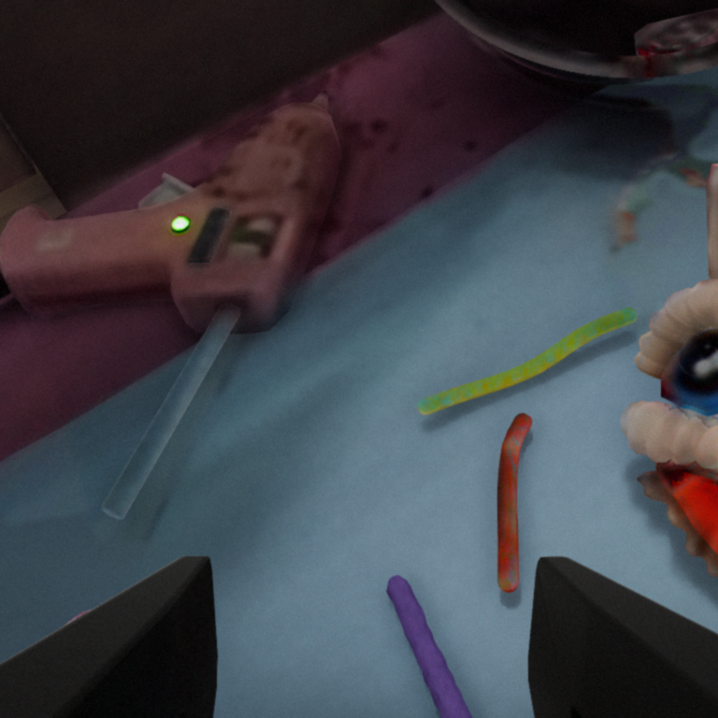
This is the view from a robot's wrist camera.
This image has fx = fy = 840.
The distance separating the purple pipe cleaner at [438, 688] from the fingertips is 13 cm.
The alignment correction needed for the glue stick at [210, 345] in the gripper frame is 5 cm to the left and 4 cm down.
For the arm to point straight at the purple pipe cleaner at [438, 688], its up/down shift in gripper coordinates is 9 cm down.
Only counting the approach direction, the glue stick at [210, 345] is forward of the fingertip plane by 18 cm.
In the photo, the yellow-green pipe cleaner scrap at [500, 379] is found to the right of the gripper.
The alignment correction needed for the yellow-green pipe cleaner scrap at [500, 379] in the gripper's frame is 4 cm to the right and 4 cm down.
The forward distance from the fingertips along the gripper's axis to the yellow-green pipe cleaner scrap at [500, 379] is 16 cm.
